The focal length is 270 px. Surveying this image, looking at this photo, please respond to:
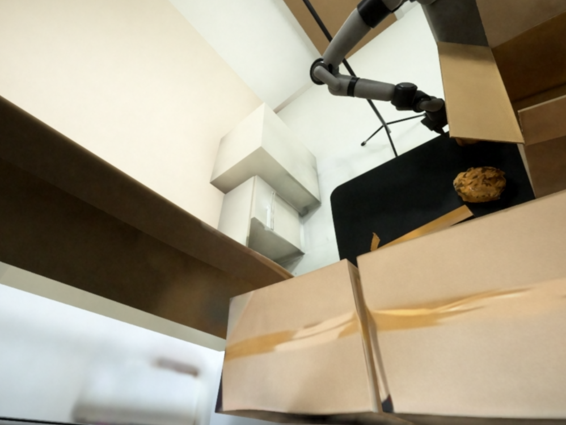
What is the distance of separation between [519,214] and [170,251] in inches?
33.39

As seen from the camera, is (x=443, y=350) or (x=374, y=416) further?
(x=374, y=416)

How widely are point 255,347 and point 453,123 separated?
748 mm

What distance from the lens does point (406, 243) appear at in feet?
1.967

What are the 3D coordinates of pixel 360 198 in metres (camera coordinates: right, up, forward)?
(0.326, 0.063, 1.210)

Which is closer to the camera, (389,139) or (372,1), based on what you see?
(372,1)

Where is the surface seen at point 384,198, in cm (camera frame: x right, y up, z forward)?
(39.8, 5.7, 113.3)

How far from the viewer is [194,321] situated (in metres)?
0.876

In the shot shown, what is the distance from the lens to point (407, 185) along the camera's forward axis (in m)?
1.099

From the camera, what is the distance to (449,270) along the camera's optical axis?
1.714ft

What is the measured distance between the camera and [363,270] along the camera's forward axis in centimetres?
62.4

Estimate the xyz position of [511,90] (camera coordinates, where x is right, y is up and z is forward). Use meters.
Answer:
(0.748, 0.407, 0.971)

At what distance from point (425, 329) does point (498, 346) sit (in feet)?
0.306

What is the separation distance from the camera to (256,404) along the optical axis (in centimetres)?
61.1

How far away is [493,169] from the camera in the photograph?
0.869m

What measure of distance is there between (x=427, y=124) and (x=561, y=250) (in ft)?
2.058

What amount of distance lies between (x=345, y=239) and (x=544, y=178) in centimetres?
59.8

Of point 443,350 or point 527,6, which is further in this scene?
point 527,6

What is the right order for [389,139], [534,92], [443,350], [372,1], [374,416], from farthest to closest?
[389,139] > [534,92] > [372,1] > [374,416] > [443,350]

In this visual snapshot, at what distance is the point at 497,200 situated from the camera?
881mm

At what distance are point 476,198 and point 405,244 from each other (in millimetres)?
434

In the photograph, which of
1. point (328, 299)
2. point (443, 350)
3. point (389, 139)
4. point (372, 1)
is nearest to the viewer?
point (443, 350)

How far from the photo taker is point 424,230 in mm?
939
